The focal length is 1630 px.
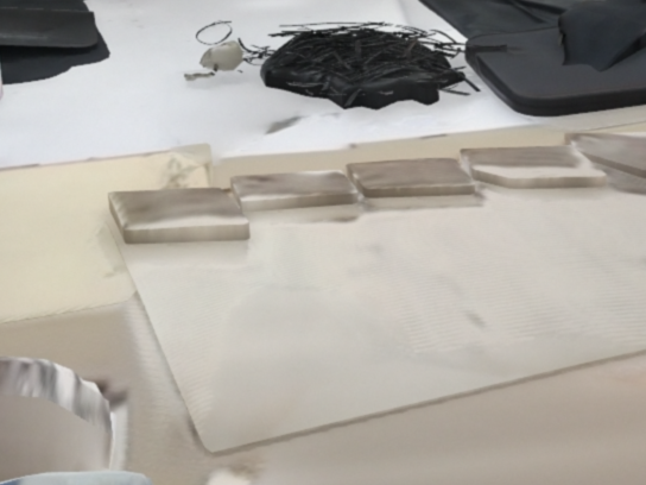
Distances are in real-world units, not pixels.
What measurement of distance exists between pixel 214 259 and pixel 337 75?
0.626 meters

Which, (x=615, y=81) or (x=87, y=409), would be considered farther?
(x=615, y=81)

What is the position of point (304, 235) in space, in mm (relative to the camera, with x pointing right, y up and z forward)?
(-24, 8, 2115)

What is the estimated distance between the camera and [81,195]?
2283 mm

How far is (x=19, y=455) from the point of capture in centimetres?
161.4

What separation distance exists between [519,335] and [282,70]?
0.933 metres

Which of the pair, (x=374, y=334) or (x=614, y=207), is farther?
(x=614, y=207)

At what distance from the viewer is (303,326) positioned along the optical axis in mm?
1889

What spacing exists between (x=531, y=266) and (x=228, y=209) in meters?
0.410

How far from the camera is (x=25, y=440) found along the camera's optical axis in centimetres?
162.0

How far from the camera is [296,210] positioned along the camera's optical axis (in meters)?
2.188

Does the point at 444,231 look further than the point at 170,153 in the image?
No

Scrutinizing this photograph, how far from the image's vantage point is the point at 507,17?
290.7 centimetres

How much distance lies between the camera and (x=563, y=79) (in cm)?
253.4

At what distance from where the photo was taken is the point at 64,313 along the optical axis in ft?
6.435

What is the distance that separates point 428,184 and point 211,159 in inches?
13.86

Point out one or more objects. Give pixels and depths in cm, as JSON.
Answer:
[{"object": "board", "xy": [499, 295], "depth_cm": 193.7}, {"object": "beige sheet", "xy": [65, 244], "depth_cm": 213.7}]

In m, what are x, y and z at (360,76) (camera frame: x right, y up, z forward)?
(0.059, 0.261, 2.572)
